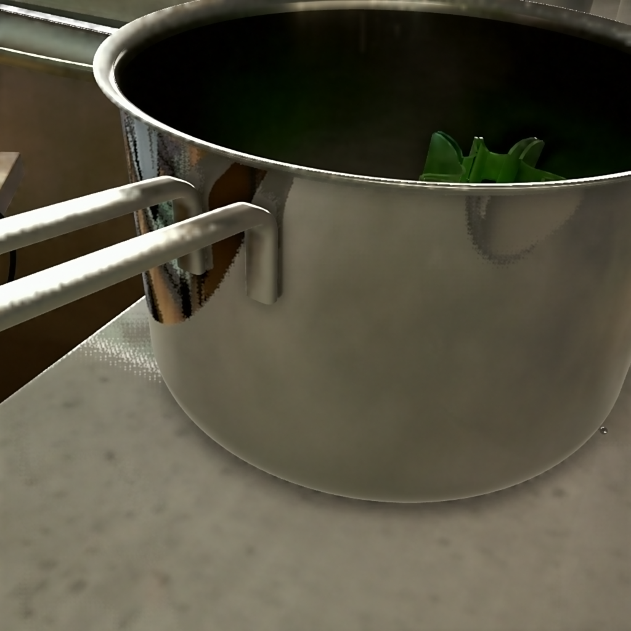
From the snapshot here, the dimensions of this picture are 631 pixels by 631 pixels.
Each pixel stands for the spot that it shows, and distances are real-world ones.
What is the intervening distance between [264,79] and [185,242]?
0.165m

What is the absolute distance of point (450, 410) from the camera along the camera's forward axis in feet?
0.577

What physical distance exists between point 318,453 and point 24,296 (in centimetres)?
10.2

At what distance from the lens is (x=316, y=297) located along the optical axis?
0.161m

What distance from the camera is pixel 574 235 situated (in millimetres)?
153

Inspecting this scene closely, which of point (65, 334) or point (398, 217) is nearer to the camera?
point (398, 217)

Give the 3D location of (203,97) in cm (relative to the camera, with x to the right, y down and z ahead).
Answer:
(-3.9, -7.7, 26.0)

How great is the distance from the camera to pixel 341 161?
12.10 inches

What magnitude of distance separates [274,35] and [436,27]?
0.061 m

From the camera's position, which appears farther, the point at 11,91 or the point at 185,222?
the point at 11,91

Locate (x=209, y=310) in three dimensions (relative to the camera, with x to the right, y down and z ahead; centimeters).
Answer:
(-2.6, -0.1, 18.1)

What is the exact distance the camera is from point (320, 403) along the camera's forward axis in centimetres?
17.9

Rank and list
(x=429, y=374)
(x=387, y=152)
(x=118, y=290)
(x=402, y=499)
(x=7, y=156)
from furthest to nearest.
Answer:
(x=118, y=290), (x=7, y=156), (x=387, y=152), (x=402, y=499), (x=429, y=374)

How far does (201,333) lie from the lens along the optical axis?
18.9cm

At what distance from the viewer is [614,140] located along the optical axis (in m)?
0.249

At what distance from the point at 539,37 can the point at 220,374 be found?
0.169 metres

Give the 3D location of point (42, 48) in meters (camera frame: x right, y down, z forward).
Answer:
(-0.314, -0.307, 0.850)

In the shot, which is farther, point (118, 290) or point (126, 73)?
point (118, 290)

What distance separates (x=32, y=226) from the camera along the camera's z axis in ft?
0.416

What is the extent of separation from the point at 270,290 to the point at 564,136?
15.8cm

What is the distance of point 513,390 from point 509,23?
0.505 ft

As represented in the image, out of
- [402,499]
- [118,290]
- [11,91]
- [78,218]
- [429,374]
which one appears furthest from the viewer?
[118,290]

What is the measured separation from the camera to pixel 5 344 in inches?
48.39
